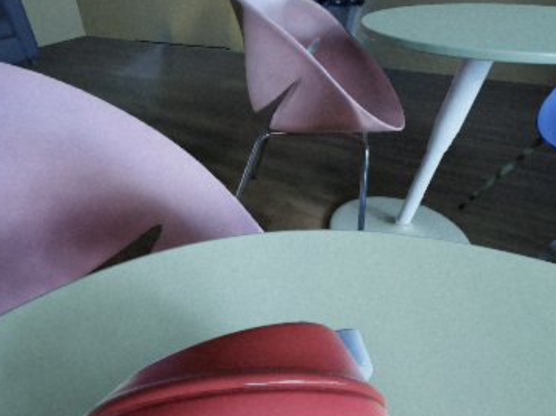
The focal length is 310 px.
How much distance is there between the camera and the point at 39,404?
115mm

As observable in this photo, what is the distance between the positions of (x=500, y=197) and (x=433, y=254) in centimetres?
158.6

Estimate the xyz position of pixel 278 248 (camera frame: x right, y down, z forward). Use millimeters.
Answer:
(-4, 30, 213)

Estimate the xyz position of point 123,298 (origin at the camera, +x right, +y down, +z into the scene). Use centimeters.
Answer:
(-9.3, 5.5, 16.6)

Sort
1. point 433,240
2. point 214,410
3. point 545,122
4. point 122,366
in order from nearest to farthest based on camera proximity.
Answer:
point 214,410
point 122,366
point 433,240
point 545,122

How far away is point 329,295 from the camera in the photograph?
186 mm

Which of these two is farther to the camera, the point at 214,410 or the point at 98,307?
the point at 98,307

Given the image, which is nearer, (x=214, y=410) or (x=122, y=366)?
(x=214, y=410)

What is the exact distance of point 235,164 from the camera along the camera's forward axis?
166.4cm

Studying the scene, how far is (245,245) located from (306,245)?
1.62 inches

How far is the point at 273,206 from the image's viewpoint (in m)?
1.394

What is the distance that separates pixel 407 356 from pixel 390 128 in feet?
2.657

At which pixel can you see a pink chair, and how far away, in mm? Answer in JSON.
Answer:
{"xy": [320, 94], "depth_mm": 833}

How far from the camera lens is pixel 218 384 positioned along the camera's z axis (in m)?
0.057

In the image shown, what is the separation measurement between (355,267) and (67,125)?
13.34 inches

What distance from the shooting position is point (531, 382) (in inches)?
6.29

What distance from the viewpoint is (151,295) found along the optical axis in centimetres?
17.0

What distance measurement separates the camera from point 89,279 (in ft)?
0.569
